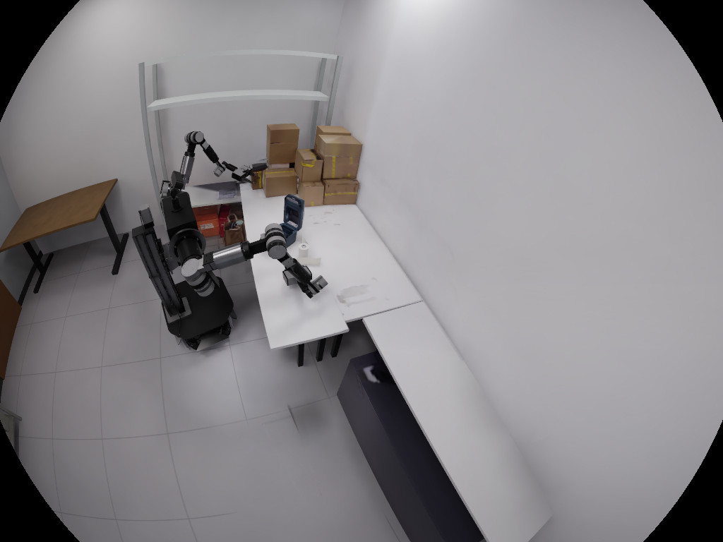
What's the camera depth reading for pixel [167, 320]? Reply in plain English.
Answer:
That's 1.50 meters.
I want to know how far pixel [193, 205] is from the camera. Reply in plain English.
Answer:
I'd say 2.16 meters.
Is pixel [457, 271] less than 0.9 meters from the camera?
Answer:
No
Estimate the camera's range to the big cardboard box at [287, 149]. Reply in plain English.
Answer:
1.94 meters.
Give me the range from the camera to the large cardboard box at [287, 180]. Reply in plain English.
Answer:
Roughly 1.99 meters from the viewpoint.
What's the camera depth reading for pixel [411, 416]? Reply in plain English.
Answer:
Maybe 1.19 meters.
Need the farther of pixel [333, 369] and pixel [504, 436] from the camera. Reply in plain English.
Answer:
pixel [333, 369]
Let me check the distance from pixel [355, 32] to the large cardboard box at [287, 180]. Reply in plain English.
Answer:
The distance is about 1.44 meters.
